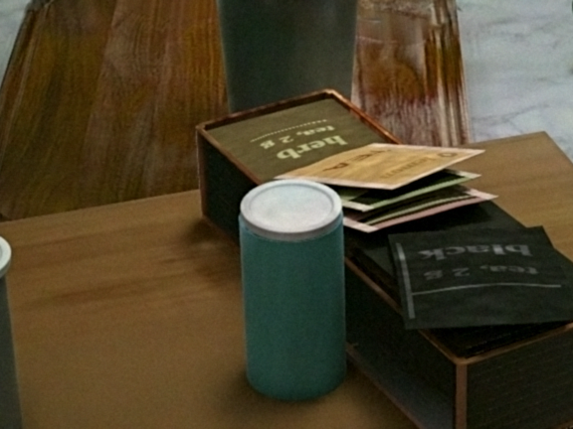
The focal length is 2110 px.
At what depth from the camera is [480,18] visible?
5.107 feet

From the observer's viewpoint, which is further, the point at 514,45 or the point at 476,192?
the point at 514,45

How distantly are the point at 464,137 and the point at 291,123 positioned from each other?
13.58 inches

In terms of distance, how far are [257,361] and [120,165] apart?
0.447 metres

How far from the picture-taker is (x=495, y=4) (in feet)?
5.174

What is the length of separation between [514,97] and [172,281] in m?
0.498

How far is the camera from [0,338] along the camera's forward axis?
0.871 metres

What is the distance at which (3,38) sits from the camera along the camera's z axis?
155.4 cm

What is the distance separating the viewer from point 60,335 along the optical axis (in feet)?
3.179

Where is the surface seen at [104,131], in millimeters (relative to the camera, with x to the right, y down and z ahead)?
(-119, -54, 1383)

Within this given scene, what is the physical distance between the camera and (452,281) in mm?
868

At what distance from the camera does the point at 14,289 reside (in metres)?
1.005

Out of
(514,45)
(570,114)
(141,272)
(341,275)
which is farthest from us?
(514,45)

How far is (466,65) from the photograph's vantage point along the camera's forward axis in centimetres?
149.0

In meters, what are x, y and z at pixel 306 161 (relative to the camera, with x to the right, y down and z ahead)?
(0.010, -0.025, 1.002)

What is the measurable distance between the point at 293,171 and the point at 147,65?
19.85 inches

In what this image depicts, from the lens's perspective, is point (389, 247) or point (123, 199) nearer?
point (389, 247)
